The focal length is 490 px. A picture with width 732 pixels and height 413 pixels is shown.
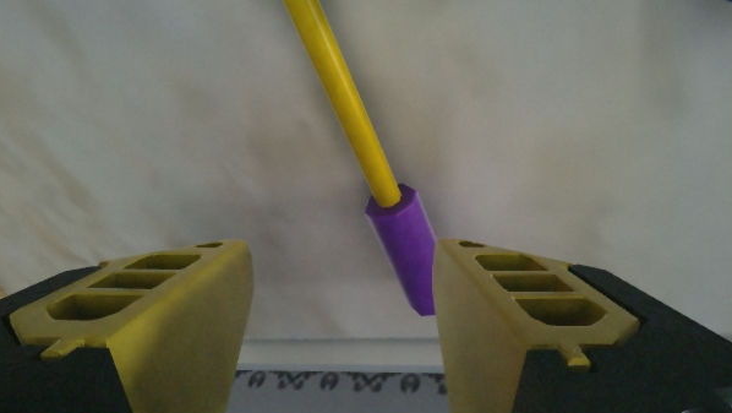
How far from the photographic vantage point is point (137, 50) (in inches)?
6.22

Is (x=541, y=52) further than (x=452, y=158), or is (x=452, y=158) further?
(x=452, y=158)

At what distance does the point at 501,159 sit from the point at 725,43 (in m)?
0.064

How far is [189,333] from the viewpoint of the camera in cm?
8.4

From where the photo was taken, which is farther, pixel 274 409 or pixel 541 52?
pixel 274 409

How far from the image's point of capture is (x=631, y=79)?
13.2 centimetres

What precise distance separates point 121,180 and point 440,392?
0.230m

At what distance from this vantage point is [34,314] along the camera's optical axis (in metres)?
0.067

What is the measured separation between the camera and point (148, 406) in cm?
7.1

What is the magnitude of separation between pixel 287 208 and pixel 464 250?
105 millimetres

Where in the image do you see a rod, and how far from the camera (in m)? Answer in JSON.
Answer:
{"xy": [387, 206], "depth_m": 0.162}

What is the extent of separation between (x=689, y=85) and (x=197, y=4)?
0.139m

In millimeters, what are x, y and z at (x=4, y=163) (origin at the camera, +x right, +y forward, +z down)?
(-154, 208, -18)

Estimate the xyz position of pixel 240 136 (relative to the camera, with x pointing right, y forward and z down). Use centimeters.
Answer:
(-4.4, 17.3, -2.5)

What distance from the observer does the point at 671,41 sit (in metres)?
0.123

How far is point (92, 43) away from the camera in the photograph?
160 mm

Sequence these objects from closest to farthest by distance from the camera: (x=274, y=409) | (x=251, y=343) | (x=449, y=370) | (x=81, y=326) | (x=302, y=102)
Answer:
1. (x=81, y=326)
2. (x=449, y=370)
3. (x=302, y=102)
4. (x=251, y=343)
5. (x=274, y=409)

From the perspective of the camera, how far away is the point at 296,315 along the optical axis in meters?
0.240
